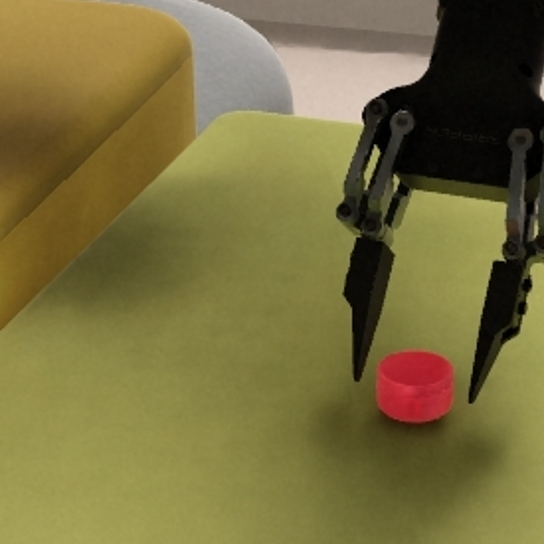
200 cm: is the surface at (214,84) farther than that from the camera? Answer yes or no.
Answer:
no
Work out how far the surface at (533,159) is from the camera's viewpoint. In cm, please. Just the number.
Answer:
76.1
Distance, the surface at (465,18) to the surface at (436,70) (cm)? Just the number.
Answer:
2.5
Depth comparison between the surface at (270,91) and the surface at (465,18): which is farther?
Answer:
surface at (270,91)
